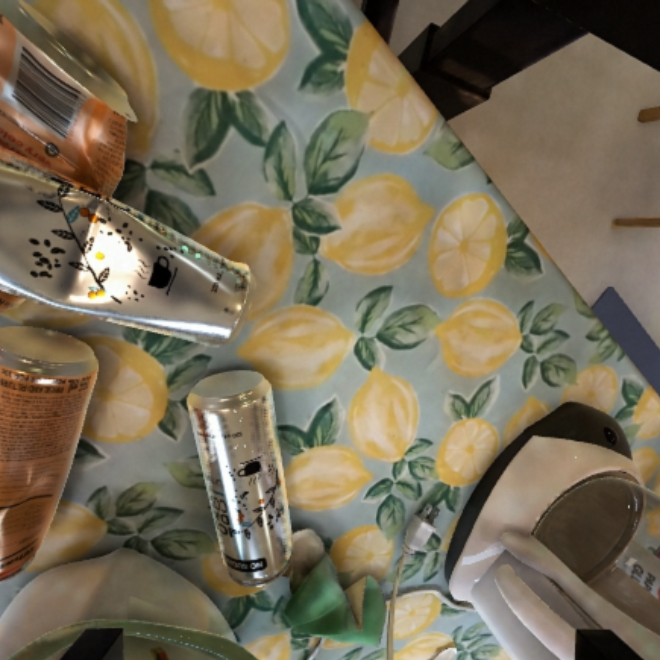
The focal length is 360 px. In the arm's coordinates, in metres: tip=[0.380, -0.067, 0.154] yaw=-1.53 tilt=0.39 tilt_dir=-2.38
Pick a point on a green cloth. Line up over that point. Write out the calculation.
Green cloth: pixel (339, 622)
Spot straight below the gripper: (251, 358)
Error right in the image ≈ 0.064 m
Error up in the image ≈ -0.260 m
Image right, in the arm's axes = (cos(yaw), sin(yaw)) = (cos(-1.53), sin(-1.53)) = (0.041, -0.999)
Image up, in the arm's axes = (-sin(yaw), cos(yaw)) = (0.999, 0.041)
Move = error right × image right + error up × image up = 0.064 × (0.041, -0.999) + (-0.260) × (0.999, 0.041) = (-0.257, -0.075) m
Target = tip + move = (0.380, -0.067) + (-0.257, -0.075) = (0.123, -0.142) m
Distance to move = √((-0.257)² + (-0.075)²) = 0.268 m
Lined up before moving (within 0.02 m)? 0.268 ≥ 0.02, so no
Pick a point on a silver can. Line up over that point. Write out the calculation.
Silver can: pixel (226, 410)
Spot straight below the gripper: (251, 358)
Error right in the image ≈ -0.022 m
Error up in the image ≈ -0.014 m
Image right, in the arm's axes = (cos(yaw), sin(yaw)) = (cos(-1.53), sin(-1.53)) = (0.041, -0.999)
Image up, in the arm's axes = (-sin(yaw), cos(yaw)) = (0.999, 0.041)
Move = error right × image right + error up × image up = -0.022 × (0.041, -0.999) + (-0.014) × (0.999, 0.041) = (-0.015, 0.021) m
Target = tip + move = (0.380, -0.067) + (-0.015, 0.021) = (0.365, -0.046) m
Distance to move = √((-0.015)² + 0.021²) = 0.026 m
Lined up before moving (within 0.02 m)? 0.026 ≥ 0.02, so no
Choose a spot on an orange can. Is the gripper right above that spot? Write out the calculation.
Orange can: pixel (9, 519)
Spot straight below the gripper: (251, 358)
Error right in the image ≈ -0.149 m
Error up in the image ≈ -0.069 m
Image right, in the arm's axes = (cos(yaw), sin(yaw)) = (cos(-1.53), sin(-1.53)) = (0.041, -0.999)
Image up, in the arm's axes = (-sin(yaw), cos(yaw)) = (0.999, 0.041)
Move = error right × image right + error up × image up = -0.149 × (0.041, -0.999) + (-0.069) × (0.999, 0.041) = (-0.075, 0.146) m
Target = tip + move = (0.380, -0.067) + (-0.075, 0.146) = (0.305, 0.079) m
Distance to move = √((-0.075)² + 0.146²) = 0.164 m
Lined up (within 0.02 m)? 0.164 ≥ 0.02, so no
